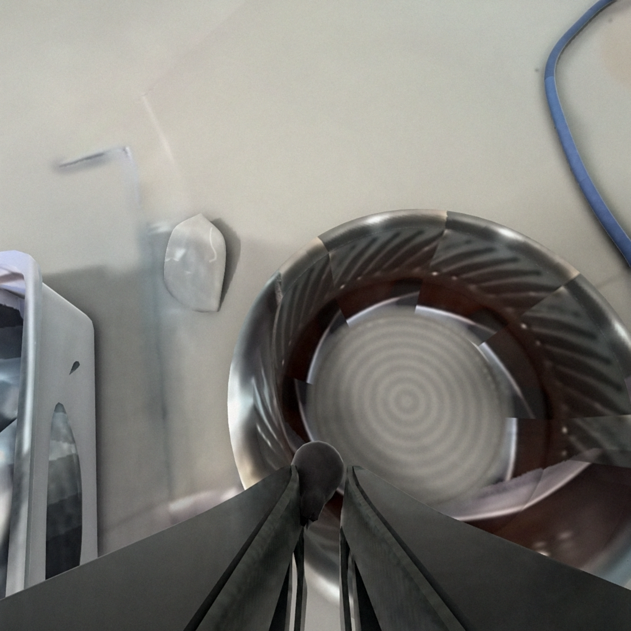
In the end effector's frame, what displacement reaches the blue cable @ (x=606, y=219) in cm?
Answer:
19.6 centimeters right, 8.5 centimeters up and 17.2 centimeters forward
